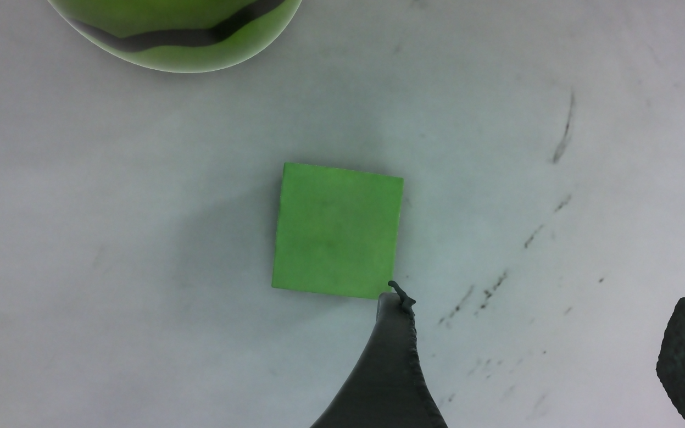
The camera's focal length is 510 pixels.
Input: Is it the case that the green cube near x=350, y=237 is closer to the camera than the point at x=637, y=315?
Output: Yes
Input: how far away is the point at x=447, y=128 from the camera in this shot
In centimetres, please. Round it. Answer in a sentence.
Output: The point at x=447, y=128 has a depth from the camera of 18 cm.
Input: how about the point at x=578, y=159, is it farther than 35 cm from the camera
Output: No
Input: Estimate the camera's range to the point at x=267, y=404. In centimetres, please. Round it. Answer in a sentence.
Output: In this image, the depth of the point at x=267, y=404 is roughly 18 cm.
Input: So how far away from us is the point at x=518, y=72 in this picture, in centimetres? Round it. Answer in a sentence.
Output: In camera coordinates, the point at x=518, y=72 has a depth of 18 cm.
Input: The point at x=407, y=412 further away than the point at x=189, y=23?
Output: No
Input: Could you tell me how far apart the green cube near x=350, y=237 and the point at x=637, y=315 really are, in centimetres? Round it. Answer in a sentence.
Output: The vector from the green cube near x=350, y=237 to the point at x=637, y=315 has a length of 11 cm.
